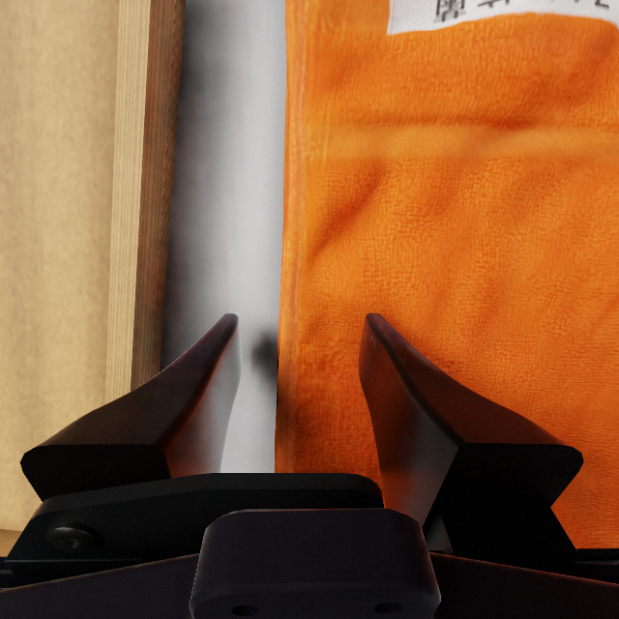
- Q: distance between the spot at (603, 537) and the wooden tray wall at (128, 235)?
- Around 22.3 cm, point to point.
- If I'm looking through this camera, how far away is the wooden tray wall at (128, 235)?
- Roughly 10.3 cm.
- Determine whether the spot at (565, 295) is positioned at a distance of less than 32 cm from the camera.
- yes
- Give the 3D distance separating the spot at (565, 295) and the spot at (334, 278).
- Close to 8.9 cm.
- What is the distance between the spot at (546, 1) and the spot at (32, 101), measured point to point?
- I get 16.1 cm.
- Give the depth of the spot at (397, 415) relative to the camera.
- I'd estimate 8.6 cm.
